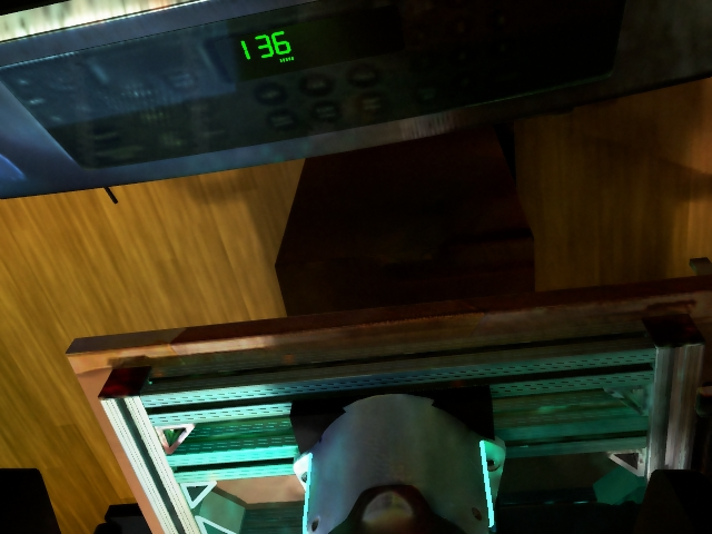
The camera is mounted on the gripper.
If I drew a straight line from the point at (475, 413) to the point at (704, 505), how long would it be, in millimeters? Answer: 472 mm
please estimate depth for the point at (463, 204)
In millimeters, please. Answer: 918 mm
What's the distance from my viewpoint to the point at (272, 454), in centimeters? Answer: 60.7 cm
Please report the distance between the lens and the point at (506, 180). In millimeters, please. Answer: 959 mm
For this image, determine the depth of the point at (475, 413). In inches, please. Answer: 21.5 in
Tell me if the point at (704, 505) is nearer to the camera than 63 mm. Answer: no
